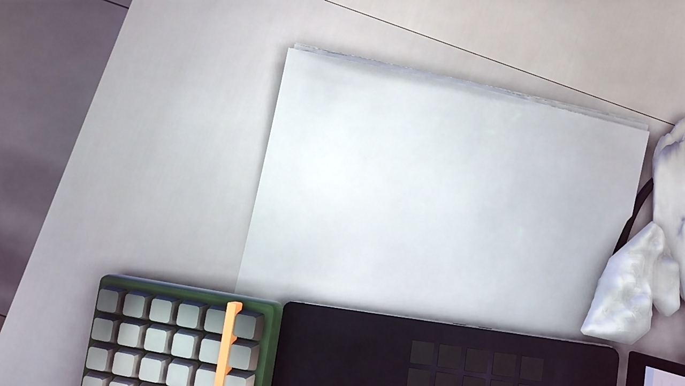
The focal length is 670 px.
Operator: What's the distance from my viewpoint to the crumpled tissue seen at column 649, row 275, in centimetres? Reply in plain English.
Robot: About 46.3 centimeters.
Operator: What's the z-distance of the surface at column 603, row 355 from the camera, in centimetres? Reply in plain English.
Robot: 46.1 centimeters or so.
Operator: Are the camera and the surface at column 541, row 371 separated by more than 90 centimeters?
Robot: No
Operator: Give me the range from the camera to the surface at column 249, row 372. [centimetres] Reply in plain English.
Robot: Around 42.4 centimeters.
